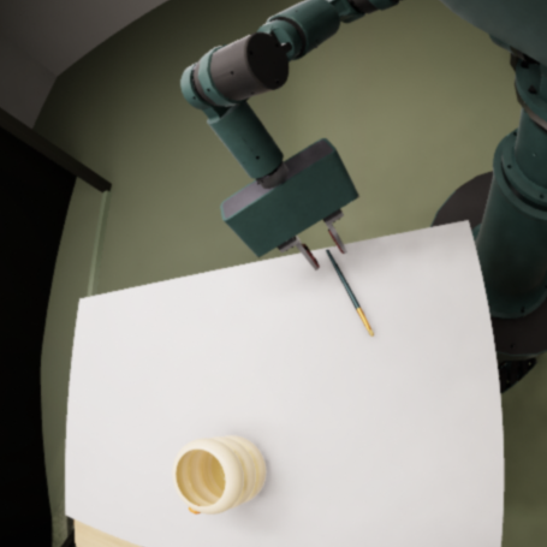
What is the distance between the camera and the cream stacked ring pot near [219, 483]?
It's roughly 48.9 cm from the lens.
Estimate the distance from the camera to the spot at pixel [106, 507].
About 55.5 cm from the camera.
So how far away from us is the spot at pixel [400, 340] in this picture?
About 46.0 cm from the camera.
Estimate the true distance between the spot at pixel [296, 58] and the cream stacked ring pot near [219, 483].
About 58.5 cm, straight-line.
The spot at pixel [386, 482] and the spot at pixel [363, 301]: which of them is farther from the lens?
The spot at pixel [363, 301] is further.
